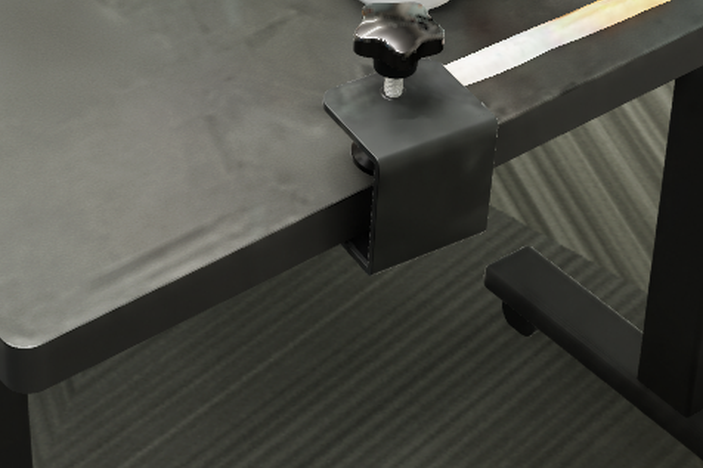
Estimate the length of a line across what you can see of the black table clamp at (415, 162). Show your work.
Real size ≈ 14.3 cm
Opposite edges: (395, 2), (427, 253)
Size in pixels = √((427 − 395)² + (253 − 2)²) = 253 px
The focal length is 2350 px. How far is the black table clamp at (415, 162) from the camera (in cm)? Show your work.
Depth = focal length × real size ÷ size in pixels = 2350 × 14.3 ÷ 253 = 132.8 cm
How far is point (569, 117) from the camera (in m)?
1.38
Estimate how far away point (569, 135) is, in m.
2.69
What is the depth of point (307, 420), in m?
2.30
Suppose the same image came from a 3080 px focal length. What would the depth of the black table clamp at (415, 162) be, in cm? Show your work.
Depth = focal length × real size ÷ size in pixels = 3080 × 14.3 ÷ 253 = 174.1 cm
